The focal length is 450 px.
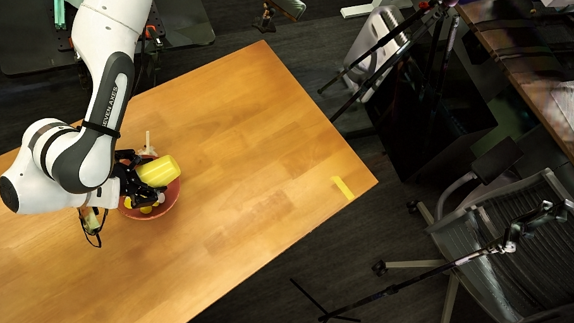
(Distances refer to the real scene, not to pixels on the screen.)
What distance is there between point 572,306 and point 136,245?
128.6 centimetres

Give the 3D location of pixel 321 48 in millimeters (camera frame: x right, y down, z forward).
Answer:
(195, -636, 2569)

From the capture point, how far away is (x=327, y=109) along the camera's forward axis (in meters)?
2.398

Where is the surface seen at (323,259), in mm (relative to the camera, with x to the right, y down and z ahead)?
(166, 439, 2029)

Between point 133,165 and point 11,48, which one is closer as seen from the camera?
point 133,165

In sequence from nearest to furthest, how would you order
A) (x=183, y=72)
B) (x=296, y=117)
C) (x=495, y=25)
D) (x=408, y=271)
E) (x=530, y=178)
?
(x=530, y=178), (x=296, y=117), (x=495, y=25), (x=408, y=271), (x=183, y=72)

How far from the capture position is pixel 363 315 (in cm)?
196.2

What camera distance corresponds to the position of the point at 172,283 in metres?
1.105

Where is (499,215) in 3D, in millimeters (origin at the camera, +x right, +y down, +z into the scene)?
(686, 173, 1446)

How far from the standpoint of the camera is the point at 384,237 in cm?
215.4

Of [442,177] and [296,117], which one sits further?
[442,177]

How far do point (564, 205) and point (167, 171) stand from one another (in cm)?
82.0

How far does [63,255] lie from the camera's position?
1.073m

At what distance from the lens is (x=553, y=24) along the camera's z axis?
1.954 metres

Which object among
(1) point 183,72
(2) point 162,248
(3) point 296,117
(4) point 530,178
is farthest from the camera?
(1) point 183,72

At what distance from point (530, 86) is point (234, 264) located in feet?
4.436

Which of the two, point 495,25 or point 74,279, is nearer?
point 74,279

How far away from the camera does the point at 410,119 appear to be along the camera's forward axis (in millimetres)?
2118

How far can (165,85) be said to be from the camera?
4.391 ft

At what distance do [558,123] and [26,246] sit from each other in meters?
1.789

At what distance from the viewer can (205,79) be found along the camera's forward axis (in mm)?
1382

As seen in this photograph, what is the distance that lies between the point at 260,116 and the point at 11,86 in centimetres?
129.8

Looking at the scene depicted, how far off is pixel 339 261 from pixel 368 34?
1.111 m
